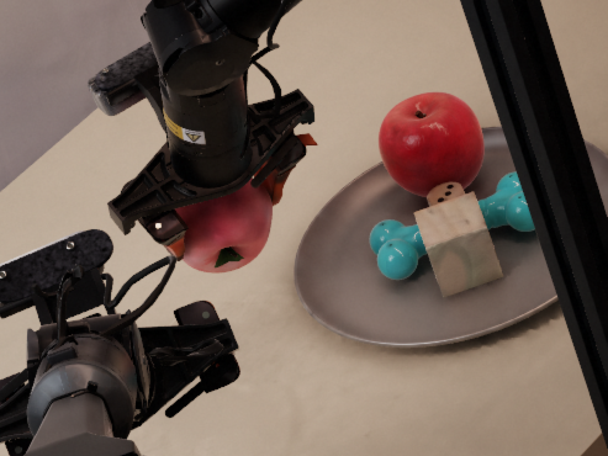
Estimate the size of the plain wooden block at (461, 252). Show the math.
Actual size ≈ 6.7 cm
Endpoints: (443, 202), (473, 286)
Size in the image = √((473 - 443)² + (286 - 202)²) = 89 px
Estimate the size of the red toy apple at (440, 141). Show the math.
Actual size ≈ 8.0 cm
Endpoints: (380, 154), (482, 132)
Size in the image = √((482 - 380)² + (154 - 132)²) = 104 px
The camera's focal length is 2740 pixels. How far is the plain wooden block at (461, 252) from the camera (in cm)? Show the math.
Depth = focal length · actual size / size in the image = 2740 · 6.7 / 89 = 206.3 cm
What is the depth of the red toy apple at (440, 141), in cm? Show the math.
Depth = focal length · actual size / size in the image = 2740 · 8.0 / 104 = 210.8 cm
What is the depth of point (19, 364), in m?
2.154
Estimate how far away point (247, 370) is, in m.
2.052
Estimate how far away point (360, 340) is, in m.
2.005
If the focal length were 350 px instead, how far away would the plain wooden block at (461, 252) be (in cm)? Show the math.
Depth = focal length · actual size / size in the image = 350 · 6.7 / 89 = 26.3 cm
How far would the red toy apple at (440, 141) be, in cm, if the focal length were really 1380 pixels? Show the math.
Depth = focal length · actual size / size in the image = 1380 · 8.0 / 104 = 106.2 cm
